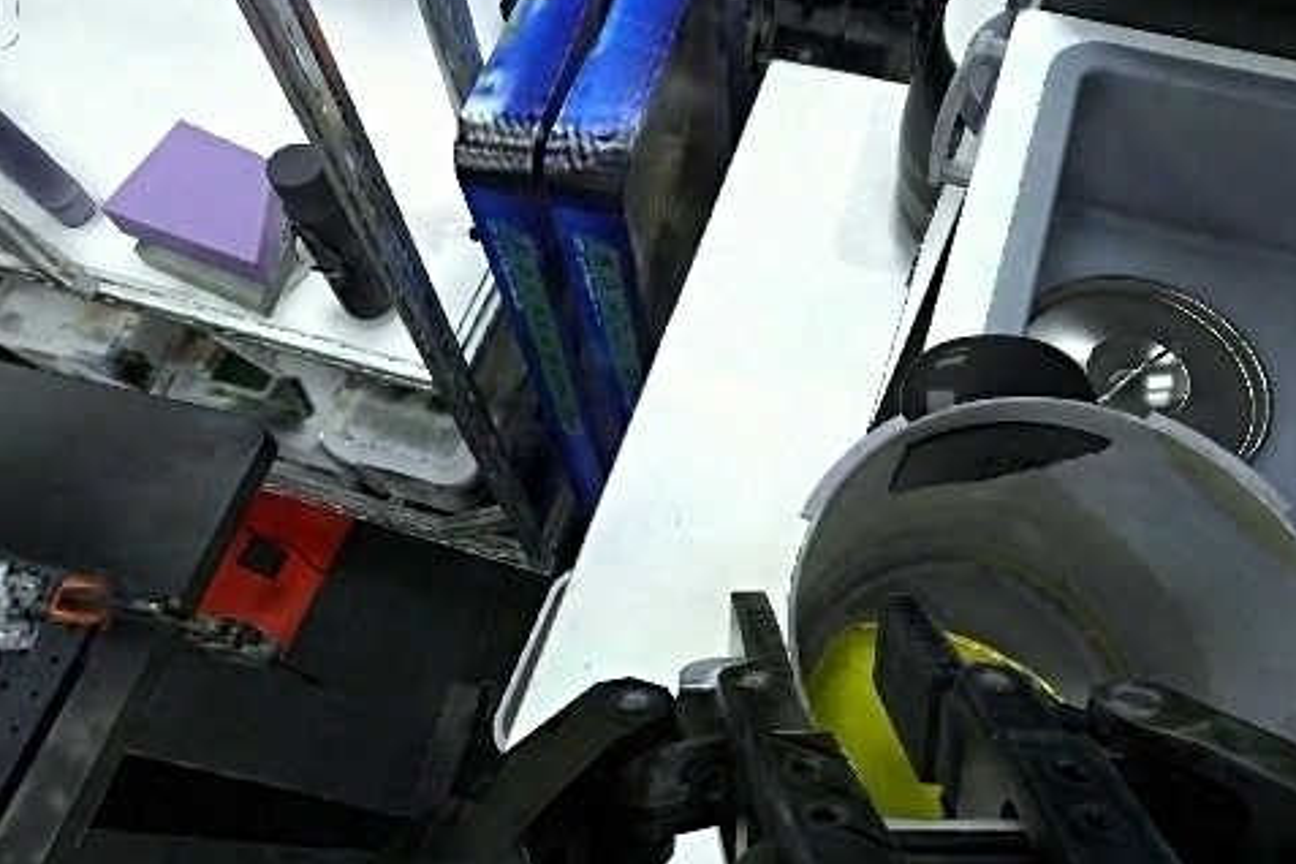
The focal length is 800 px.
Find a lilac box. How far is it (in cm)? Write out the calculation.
Location: (221, 205)
Edge pixels: (133, 169), (284, 225)
Apparent size = √((284 - 133)² + (225 - 169)²) = 161 px
Physical size ≈ 22.3 cm
Distance = focal length × physical size / apparent size = 800 × 22.3 / 161 = 110.8 cm
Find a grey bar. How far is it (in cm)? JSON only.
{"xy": [12, 240], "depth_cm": 114.9}
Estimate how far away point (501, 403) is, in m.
1.533
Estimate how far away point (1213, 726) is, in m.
0.110
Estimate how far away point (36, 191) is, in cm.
117.4
